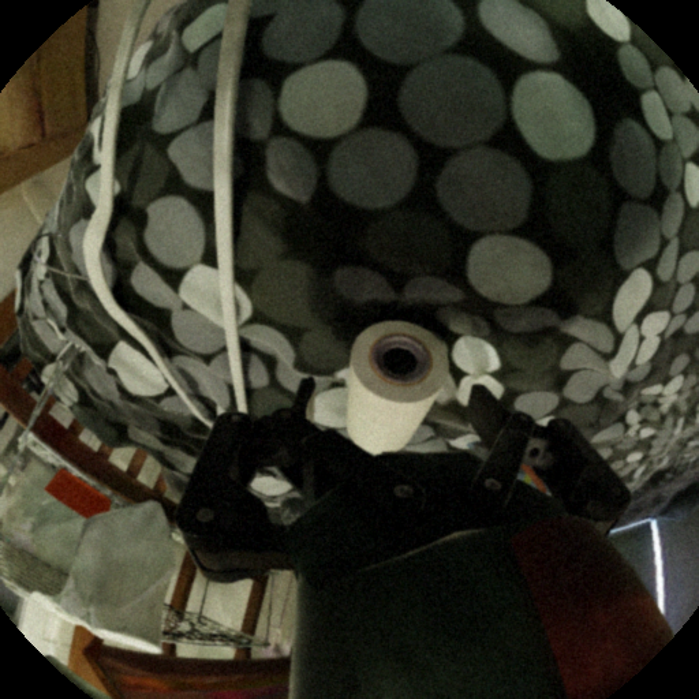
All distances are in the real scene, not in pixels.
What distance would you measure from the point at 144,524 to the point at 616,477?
0.48m

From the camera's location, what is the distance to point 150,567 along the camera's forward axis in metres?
0.26

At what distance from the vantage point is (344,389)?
0.27 m

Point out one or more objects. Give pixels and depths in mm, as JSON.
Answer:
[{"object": "white cloth", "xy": [122, 556], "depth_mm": 231}, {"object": "white clothes hanger", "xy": [225, 67], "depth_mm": 81}, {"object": "white wire rack", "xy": [49, 449], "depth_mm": 218}]

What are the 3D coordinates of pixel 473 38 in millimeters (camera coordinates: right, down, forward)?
(49, -124, 65)

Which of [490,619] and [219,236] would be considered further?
[219,236]

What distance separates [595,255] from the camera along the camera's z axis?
10.6 cm

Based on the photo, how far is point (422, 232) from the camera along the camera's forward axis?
131mm

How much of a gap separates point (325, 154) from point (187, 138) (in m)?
0.09

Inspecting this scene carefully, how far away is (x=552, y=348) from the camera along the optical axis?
177 mm

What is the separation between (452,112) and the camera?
92 mm

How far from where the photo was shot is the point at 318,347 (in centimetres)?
21.3

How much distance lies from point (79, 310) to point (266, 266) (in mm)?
285

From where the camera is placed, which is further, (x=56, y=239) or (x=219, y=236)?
(x=56, y=239)

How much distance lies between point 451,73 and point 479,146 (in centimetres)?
3.5

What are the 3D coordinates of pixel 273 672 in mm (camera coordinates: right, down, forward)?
(-313, 1336, 682)

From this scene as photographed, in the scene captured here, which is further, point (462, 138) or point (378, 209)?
point (378, 209)

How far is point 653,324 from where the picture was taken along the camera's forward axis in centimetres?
13.6
